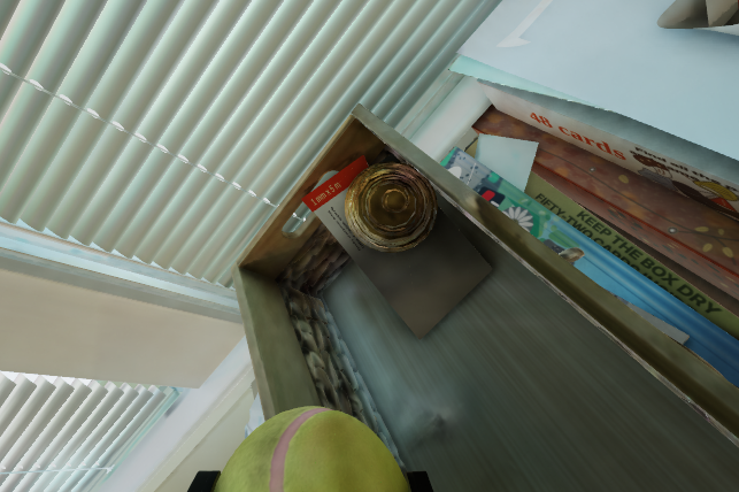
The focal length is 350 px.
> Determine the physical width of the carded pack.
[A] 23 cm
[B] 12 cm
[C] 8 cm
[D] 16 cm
C
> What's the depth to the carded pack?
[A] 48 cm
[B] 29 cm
B
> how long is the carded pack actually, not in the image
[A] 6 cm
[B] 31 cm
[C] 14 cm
C
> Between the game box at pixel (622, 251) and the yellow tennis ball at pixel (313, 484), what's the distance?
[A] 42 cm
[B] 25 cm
B
